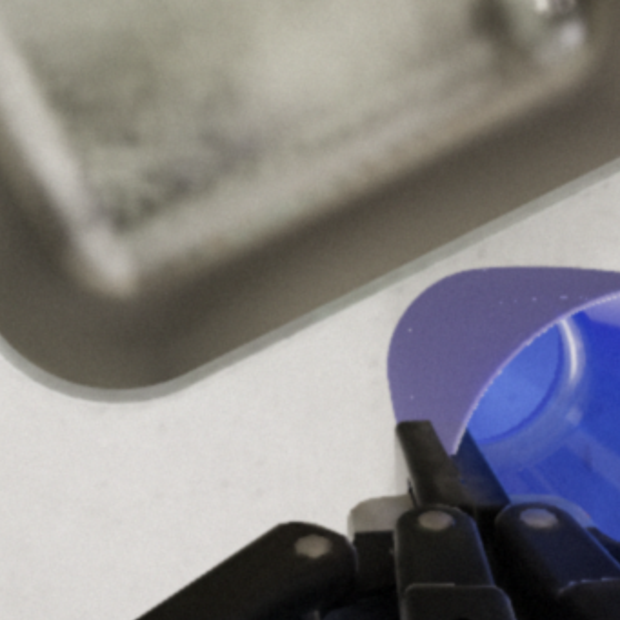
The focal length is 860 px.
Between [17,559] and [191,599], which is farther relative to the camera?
[17,559]

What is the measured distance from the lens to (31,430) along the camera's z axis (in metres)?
0.251

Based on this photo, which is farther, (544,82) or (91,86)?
(544,82)

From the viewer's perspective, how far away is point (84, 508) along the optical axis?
262 mm

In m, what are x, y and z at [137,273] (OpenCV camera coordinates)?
(-0.080, -0.017, 0.390)

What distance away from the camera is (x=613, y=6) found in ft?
1.244

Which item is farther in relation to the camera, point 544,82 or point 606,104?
point 544,82

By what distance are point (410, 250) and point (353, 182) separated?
0.098m

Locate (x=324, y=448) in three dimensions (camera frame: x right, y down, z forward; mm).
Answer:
(4, 43, 273)

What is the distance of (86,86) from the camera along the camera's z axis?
37.1cm

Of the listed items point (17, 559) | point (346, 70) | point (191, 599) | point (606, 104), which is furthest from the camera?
point (346, 70)

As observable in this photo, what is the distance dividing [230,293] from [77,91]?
0.119m

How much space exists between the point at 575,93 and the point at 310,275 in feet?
0.507

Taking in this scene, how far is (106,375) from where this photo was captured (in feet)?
0.986

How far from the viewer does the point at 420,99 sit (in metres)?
0.401

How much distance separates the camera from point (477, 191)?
1.068 feet

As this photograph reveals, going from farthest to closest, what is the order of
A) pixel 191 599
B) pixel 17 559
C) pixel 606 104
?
pixel 606 104 → pixel 17 559 → pixel 191 599

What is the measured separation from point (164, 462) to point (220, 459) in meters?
0.017

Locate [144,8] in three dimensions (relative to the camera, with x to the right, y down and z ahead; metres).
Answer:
(-0.073, -0.133, 0.368)

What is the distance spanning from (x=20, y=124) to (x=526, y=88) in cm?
23.0

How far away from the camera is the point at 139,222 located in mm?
393

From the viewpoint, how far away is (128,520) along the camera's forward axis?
266 millimetres
